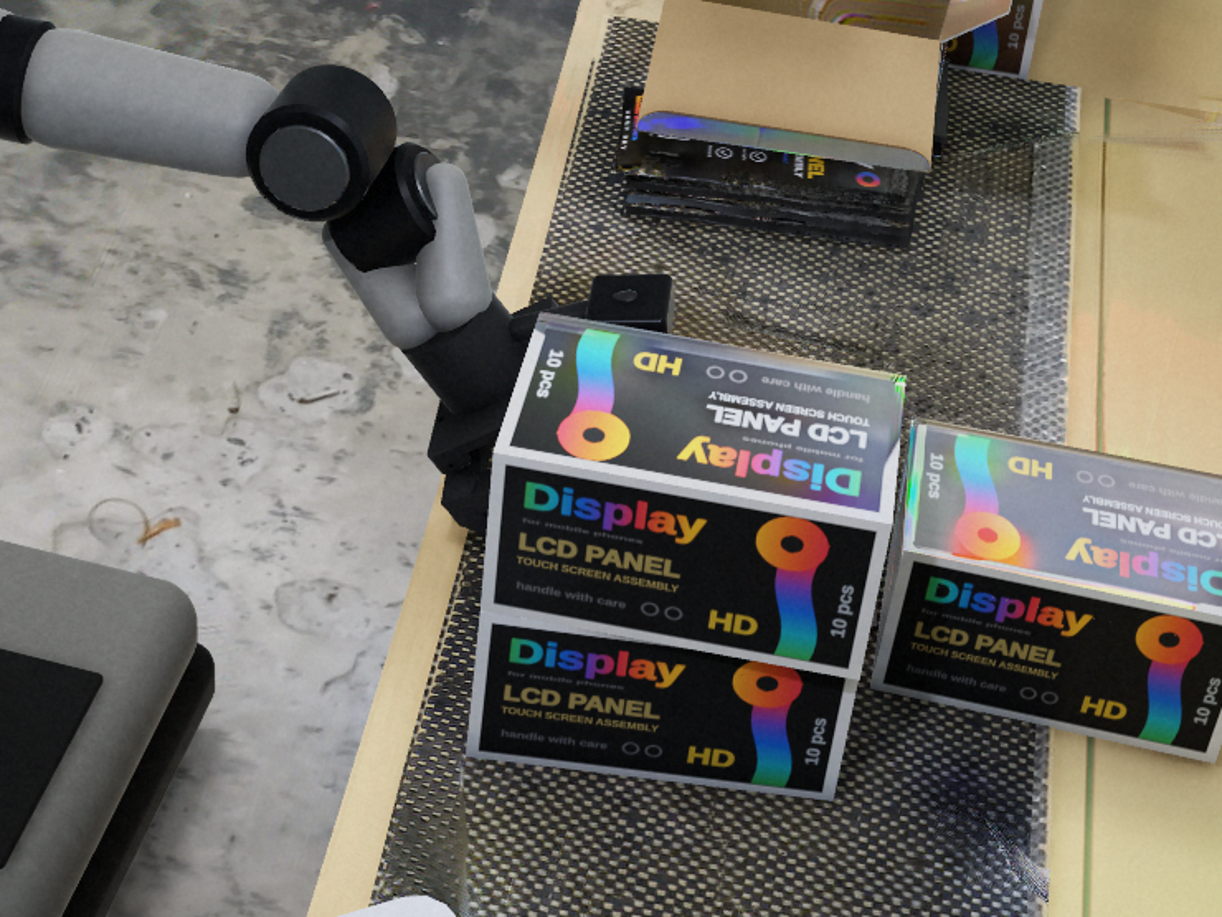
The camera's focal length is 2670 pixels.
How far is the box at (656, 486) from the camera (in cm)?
118.7
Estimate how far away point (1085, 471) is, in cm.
135.9
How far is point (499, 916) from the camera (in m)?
1.248
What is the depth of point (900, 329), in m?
1.592
